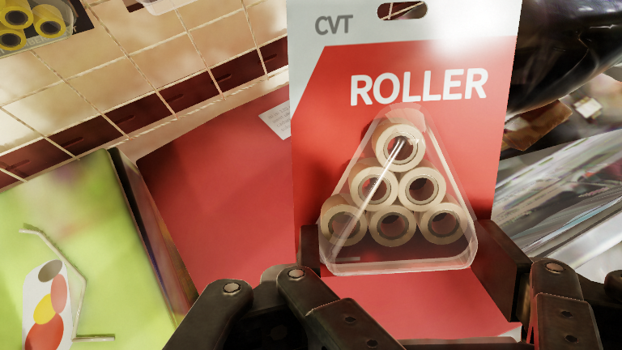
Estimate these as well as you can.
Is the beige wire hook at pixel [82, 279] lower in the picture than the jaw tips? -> Yes.
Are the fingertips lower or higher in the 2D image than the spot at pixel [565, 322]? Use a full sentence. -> In the 2D image, the fingertips appear higher than the spot at pixel [565, 322].
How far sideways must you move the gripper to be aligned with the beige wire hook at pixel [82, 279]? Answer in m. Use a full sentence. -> The side offset from the fingertips to the beige wire hook at pixel [82, 279] works out to 0.219 m to the left.
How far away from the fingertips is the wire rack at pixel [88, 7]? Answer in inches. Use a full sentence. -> Right now, the wire rack at pixel [88, 7] is 9.6 in from the gripper tips.
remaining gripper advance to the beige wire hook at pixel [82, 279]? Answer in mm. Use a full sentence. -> Along where the gripper points, the separation between its tips and the beige wire hook at pixel [82, 279] is 137 mm.
